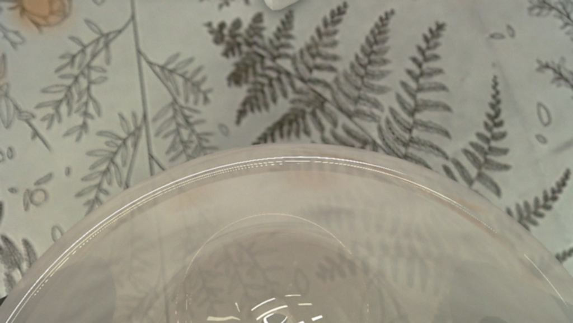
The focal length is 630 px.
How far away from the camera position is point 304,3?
0.24 metres

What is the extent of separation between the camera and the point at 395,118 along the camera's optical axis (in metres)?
0.24

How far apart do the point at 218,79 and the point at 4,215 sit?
0.09m

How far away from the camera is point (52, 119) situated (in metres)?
0.24

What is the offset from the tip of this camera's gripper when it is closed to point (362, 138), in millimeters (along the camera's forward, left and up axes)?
(119, -29, 25)

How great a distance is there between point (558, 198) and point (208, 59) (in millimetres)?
140

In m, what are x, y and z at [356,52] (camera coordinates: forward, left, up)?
(0.241, -0.026, 0.041)

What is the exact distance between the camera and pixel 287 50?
24.1cm

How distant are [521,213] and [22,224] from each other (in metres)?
0.18

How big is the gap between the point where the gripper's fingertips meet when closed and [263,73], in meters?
0.13

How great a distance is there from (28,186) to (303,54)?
0.11 meters

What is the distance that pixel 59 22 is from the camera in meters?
0.24

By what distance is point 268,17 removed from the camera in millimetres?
243

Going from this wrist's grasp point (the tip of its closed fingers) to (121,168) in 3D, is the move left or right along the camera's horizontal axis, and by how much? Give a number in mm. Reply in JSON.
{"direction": "left", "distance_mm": 61}

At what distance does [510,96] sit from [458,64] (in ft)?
0.07

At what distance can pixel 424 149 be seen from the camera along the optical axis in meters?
0.24

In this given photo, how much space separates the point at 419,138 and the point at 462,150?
0.053ft

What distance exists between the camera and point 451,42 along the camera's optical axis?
0.24 m

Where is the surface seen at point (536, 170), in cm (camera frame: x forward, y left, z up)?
(23.5, -9.2, -0.3)

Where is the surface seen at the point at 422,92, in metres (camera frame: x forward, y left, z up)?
(0.239, -0.051, 0.026)

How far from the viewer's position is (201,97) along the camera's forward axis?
239 millimetres
